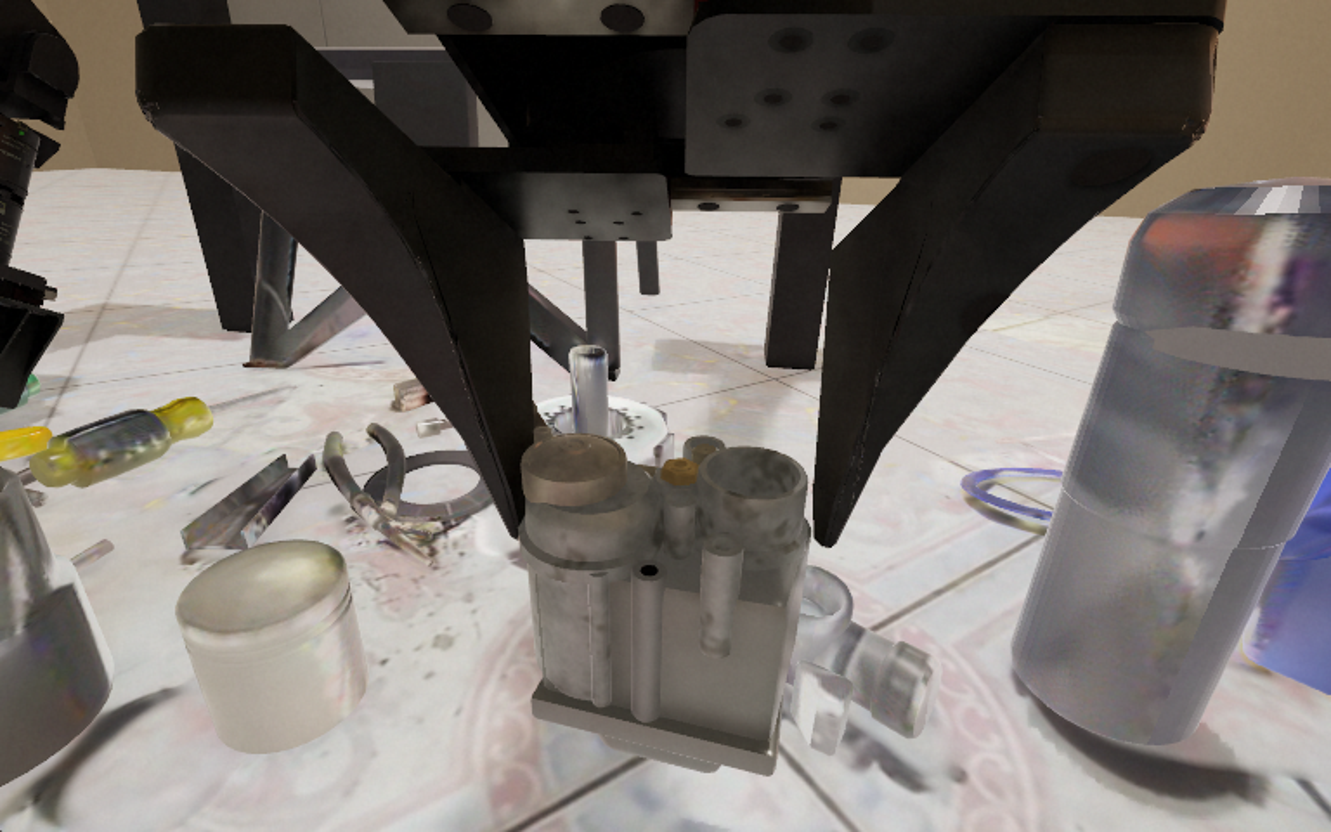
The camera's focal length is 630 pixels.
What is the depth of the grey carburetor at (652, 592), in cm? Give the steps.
True size: about 6.5 cm
Opposite edges: (528, 573), (798, 615)
Size in the image = sqrt((798 - 528)^2 + (615 - 573)^2) = 273 px
Distance = focal length * true size / size in the image = 630 * 6.5 / 273 = 15.0 cm
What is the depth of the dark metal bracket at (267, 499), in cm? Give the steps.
True size: about 9.1 cm
Opposite edges: (200, 549), (315, 464)
Size in the image = sqrt((315 - 200)^2 + (549 - 464)^2) = 143 px
Distance = focal length * true size / size in the image = 630 * 9.1 / 143 = 40.1 cm
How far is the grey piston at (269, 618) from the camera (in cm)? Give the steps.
True size: about 8.2 cm
Opposite edges: (247, 548), (308, 741)
Size in the image = sqrt((308 - 247)^2 + (741 - 548)^2) = 202 px
Distance = focal length * true size / size in the image = 630 * 8.2 / 202 = 25.6 cm
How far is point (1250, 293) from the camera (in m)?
0.197
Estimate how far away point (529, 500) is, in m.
0.150
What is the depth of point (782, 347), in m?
0.668
